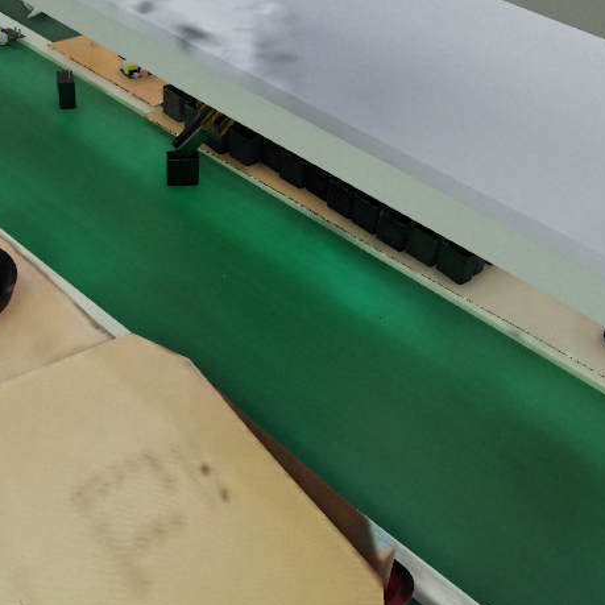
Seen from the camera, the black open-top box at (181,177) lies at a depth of 58in.
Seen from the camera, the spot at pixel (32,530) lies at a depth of 32in.
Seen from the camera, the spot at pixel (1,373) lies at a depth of 43in.
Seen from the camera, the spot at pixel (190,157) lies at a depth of 59in.
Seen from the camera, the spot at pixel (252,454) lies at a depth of 37in.
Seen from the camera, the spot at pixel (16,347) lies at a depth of 45in.
